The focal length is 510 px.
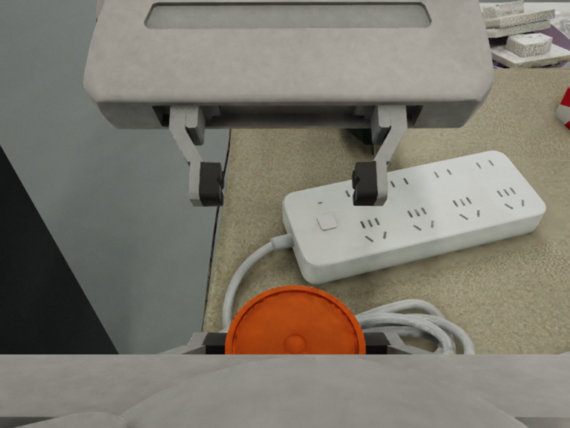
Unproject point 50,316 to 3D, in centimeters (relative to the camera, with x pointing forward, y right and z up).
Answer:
(80.1, -36.5, -15.9)

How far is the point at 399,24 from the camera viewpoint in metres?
0.259

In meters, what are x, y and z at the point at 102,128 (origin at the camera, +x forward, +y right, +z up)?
(1.784, -0.633, 0.295)

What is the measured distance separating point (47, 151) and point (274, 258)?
151.0 centimetres

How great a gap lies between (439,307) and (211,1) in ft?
0.930

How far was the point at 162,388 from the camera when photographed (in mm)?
117

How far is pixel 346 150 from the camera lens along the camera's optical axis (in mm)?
528

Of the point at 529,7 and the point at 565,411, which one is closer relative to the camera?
the point at 565,411

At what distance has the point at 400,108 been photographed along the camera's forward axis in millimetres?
251

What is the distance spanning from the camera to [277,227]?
0.462 meters

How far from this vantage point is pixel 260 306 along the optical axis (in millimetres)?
178

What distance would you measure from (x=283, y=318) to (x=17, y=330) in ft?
2.310

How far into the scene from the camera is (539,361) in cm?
13.2

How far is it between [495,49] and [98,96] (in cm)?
57.7

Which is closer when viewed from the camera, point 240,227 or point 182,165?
point 240,227

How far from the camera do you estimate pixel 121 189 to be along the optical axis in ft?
5.237
